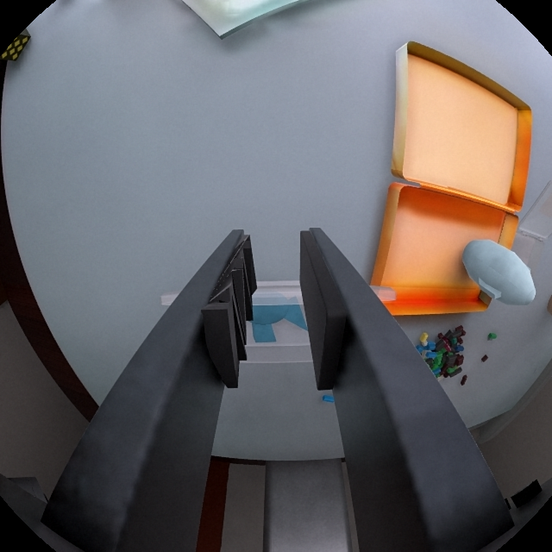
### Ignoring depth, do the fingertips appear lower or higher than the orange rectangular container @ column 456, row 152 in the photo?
lower

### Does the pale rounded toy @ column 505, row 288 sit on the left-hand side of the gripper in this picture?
no

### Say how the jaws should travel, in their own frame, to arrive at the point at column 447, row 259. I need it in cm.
13.6 cm right, 2.7 cm down, 7.5 cm forward

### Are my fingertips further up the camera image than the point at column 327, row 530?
yes

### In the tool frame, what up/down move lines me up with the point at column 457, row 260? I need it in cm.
2.8 cm down

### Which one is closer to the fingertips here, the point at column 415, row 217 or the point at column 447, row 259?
the point at column 415, row 217

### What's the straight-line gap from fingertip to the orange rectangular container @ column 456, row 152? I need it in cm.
15.6 cm

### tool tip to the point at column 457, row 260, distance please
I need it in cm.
16.9 cm

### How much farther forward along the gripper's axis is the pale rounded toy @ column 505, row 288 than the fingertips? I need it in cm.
1.8 cm

